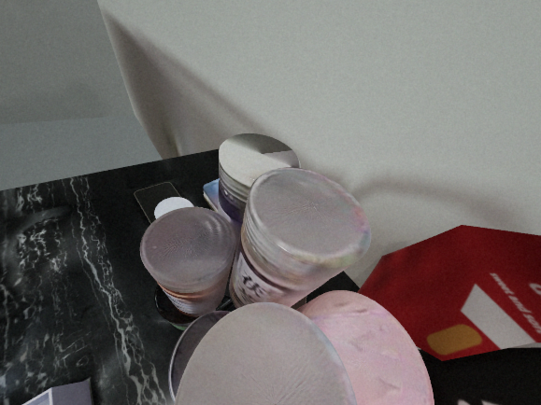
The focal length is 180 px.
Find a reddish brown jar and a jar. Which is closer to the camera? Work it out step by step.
Reddish brown jar: pixel (191, 256), depth ~ 11.1 cm
Jar: pixel (323, 218), depth ~ 8.3 cm
Depths: 8.3 < 11.1
Answer: jar
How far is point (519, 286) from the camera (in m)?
0.114
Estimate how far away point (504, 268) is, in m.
0.122
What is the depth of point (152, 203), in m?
0.363
